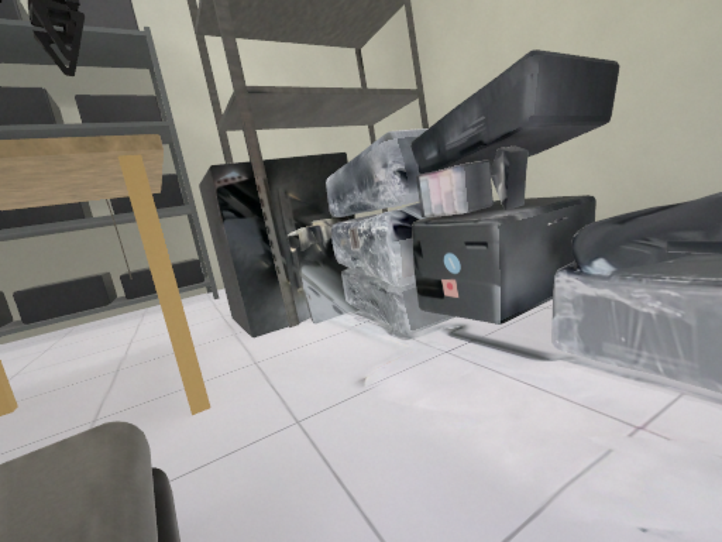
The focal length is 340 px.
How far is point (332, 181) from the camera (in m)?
1.198
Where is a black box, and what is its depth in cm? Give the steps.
Location: (464, 229)
Edges: (494, 323), (510, 147)
Apparent span = √((510 − 494)² + (323 − 147)²) = 177 px
Physical span ≈ 34.3 cm
Distance from the camera = focal length × physical span ÷ apparent span = 340 × 34.3 ÷ 177 = 65.9 cm
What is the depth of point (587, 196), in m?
0.801
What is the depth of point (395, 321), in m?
1.003
